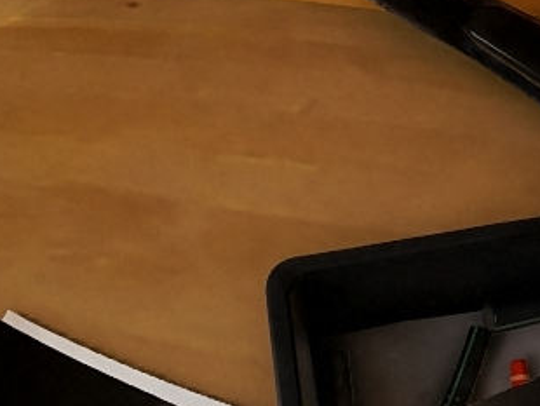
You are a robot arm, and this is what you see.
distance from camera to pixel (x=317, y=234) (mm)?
237 millimeters
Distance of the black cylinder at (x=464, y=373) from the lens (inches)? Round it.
7 inches
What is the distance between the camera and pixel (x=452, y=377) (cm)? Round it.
19 centimeters
